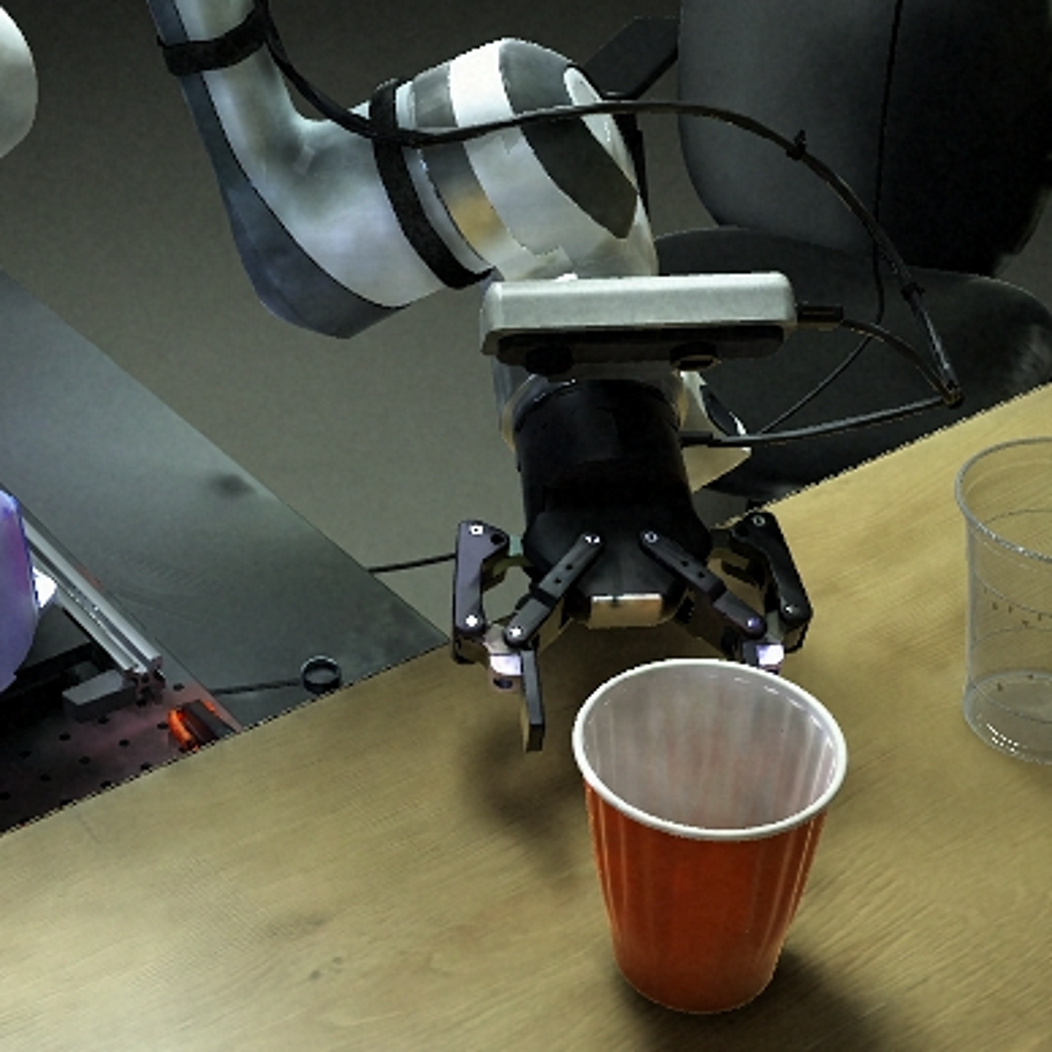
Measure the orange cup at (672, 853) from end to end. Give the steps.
Real span ≈ 13.0 cm
Edges: (626, 980), (741, 664)
Span in pixels = sqrt((741 - 626)^2 + (980 - 664)^2) = 336 px
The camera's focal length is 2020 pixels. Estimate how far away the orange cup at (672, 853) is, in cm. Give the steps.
Depth = focal length * real span / span in pixels = 2020 * 13.0 / 336 = 78.2 cm
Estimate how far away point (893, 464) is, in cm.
110.1
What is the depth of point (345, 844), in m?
0.868
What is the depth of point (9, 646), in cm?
117.1
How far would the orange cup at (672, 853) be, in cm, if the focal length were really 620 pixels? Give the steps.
Depth = focal length * real span / span in pixels = 620 * 13.0 / 336 = 24.0 cm
